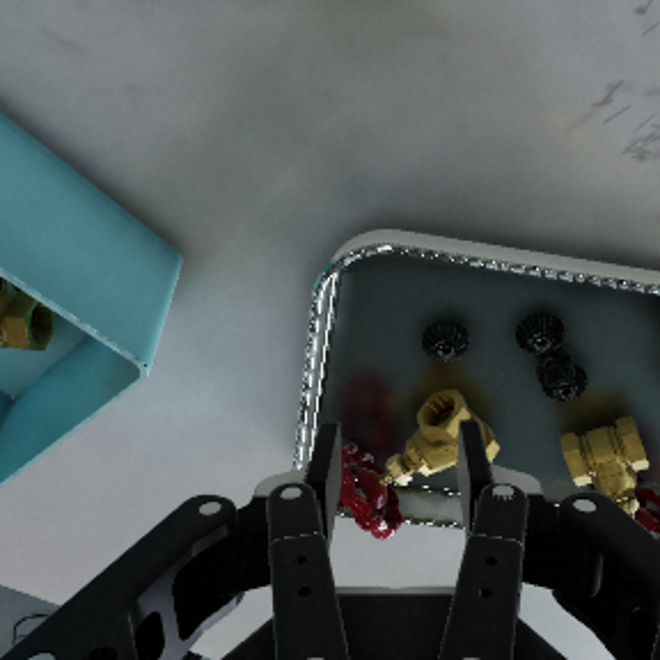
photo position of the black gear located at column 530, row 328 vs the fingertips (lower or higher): higher
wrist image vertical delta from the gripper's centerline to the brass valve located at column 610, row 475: 2.5 in down
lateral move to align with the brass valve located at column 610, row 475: 4.0 in right
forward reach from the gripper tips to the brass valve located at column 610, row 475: 3.3 in
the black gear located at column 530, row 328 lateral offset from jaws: 2.2 in right
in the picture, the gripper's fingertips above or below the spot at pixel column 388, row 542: above
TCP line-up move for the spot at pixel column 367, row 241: 0.5 in left, 2.2 in up
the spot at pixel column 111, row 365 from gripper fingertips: 4.5 in
